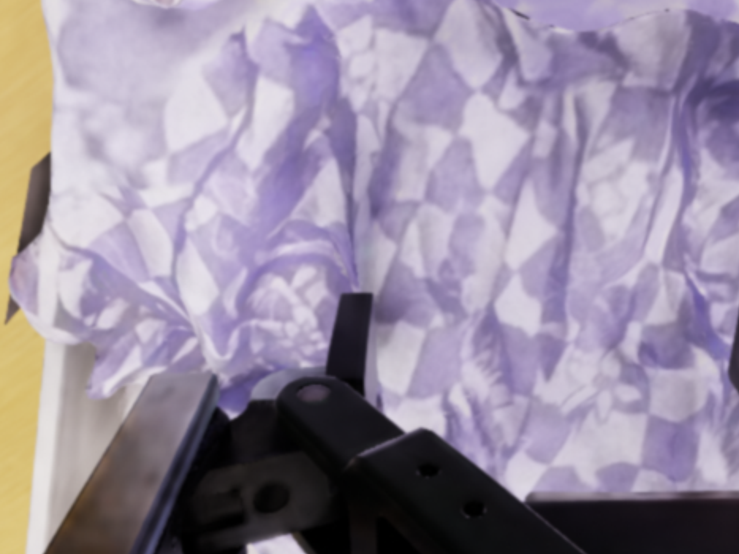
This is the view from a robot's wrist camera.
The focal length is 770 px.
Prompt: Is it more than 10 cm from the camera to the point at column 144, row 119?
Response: Yep.

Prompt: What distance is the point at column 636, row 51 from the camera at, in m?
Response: Roughly 0.147 m.

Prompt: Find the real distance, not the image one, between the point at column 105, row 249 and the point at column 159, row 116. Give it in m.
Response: It comes to 0.039 m.

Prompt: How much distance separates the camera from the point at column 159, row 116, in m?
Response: Somewhere near 0.169 m.

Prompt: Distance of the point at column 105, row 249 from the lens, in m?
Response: Its depth is about 0.189 m.

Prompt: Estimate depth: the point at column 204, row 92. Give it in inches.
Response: It's 6.6 in away.

